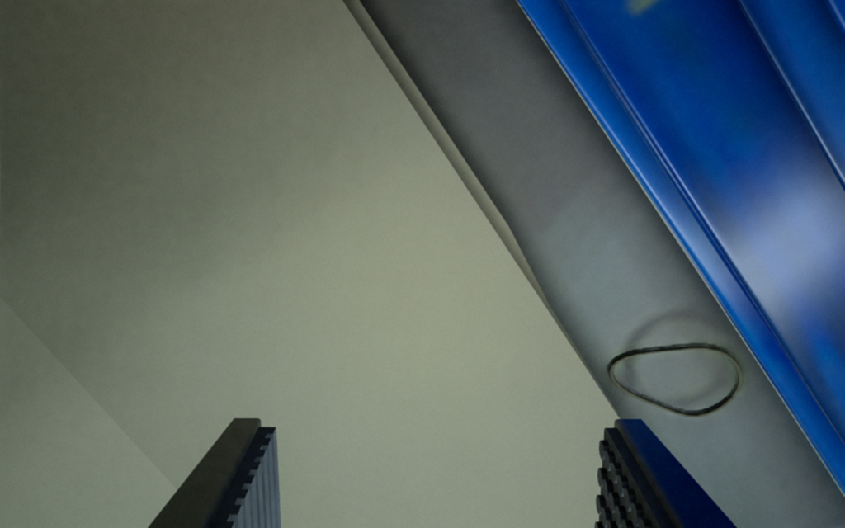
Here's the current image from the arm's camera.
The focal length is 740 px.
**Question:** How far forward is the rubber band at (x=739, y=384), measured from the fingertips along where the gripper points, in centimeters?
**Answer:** 11.4 cm

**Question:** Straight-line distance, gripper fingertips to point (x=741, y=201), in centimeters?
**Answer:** 11.5 cm

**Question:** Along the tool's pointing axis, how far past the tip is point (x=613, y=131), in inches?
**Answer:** 3.5 in

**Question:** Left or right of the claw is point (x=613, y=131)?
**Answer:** Right

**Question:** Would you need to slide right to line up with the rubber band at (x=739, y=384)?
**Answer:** Yes

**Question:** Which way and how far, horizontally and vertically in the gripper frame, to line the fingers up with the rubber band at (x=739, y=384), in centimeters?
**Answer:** 10.4 cm to the right, 2.9 cm down

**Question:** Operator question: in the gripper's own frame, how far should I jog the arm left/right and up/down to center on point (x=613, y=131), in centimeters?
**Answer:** 5.0 cm to the right, 5.6 cm up

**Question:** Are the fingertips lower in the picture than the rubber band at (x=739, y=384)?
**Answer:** Yes

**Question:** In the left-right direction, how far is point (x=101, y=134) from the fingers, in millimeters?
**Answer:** 94 mm to the left

